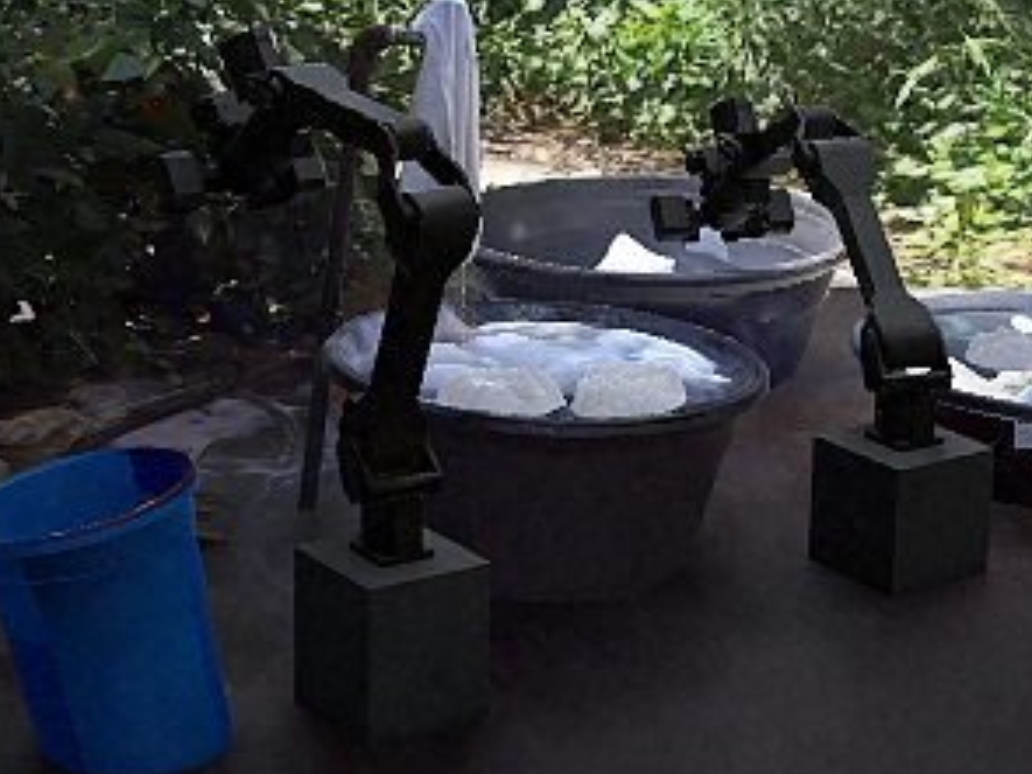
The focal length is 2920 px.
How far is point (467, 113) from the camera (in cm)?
331.7
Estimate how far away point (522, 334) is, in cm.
340.5
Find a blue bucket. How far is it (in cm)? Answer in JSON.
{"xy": [103, 611], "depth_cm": 272.3}
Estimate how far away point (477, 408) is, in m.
3.103
